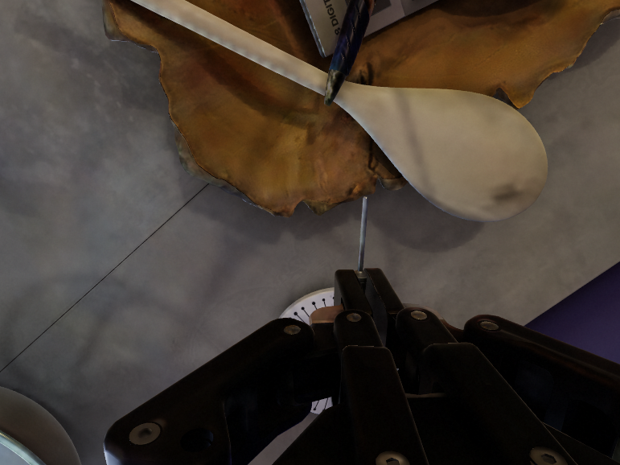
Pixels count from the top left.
The wooden spoon at x=424, y=137 is positioned to the gripper's right.
The gripper's remaining advance to be level with the dark pen is 5.9 cm.
To bring the jaws onto the dark pen vertically in the wrist view, the gripper should travel 9.9 cm up.
In the gripper's frame, the wooden spoon at x=424, y=137 sits relative to its pointing line, up or down, at 5.4 cm up.
